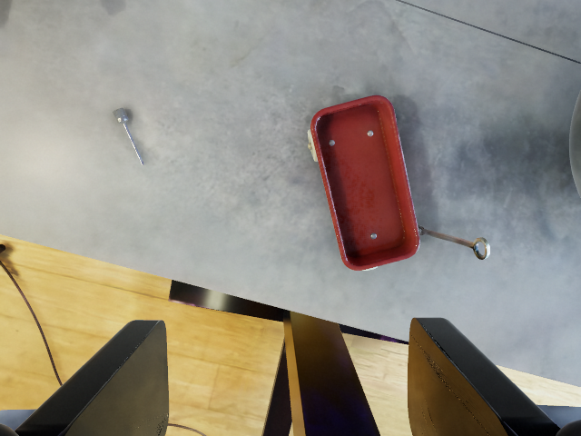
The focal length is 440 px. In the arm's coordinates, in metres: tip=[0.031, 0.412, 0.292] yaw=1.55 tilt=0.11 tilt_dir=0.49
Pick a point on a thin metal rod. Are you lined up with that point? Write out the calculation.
Thin metal rod: pixel (118, 113)
Spot straight below the gripper: (273, 199)
Gap right in the picture ≈ -0.098 m
Gap up in the picture ≈ 0.057 m
Picture right, in the arm's axes = (cos(yaw), sin(yaw)) = (cos(1.55), sin(1.55)) = (0.021, 1.000)
Picture up, in the arm's axes = (-sin(yaw), cos(yaw)) = (-1.000, 0.021)
Move = gap right × picture right + gap up × picture up = -0.098 × (0.021, 1.000) + 0.057 × (-1.000, 0.021) = (-0.059, -0.097) m
New position = tip + move = (0.031, 0.412) + (-0.059, -0.097) = (-0.028, 0.315) m
Length of the move = √((-0.059)² + (-0.097)²) = 0.114 m
Lined up (within 0.02 m)? 0.114 ≥ 0.02, so no
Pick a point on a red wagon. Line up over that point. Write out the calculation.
Red wagon: pixel (355, 188)
Spot straight below the gripper: (273, 199)
Gap right in the picture ≈ 0.052 m
Gap up in the picture ≈ 0.010 m
Picture right, in the arm's axes = (cos(yaw), sin(yaw)) = (cos(1.55), sin(1.55)) = (0.021, 1.000)
Picture up, in the arm's axes = (-sin(yaw), cos(yaw)) = (-1.000, 0.021)
Move = gap right × picture right + gap up × picture up = 0.052 × (0.021, 1.000) + 0.010 × (-1.000, 0.021) = (-0.009, 0.052) m
New position = tip + move = (0.031, 0.412) + (-0.009, 0.052) = (0.022, 0.464) m
Length of the move = √((-0.009)² + 0.052²) = 0.053 m
Lined up already (within 0.02 m)? 0.053 ≥ 0.02, so no
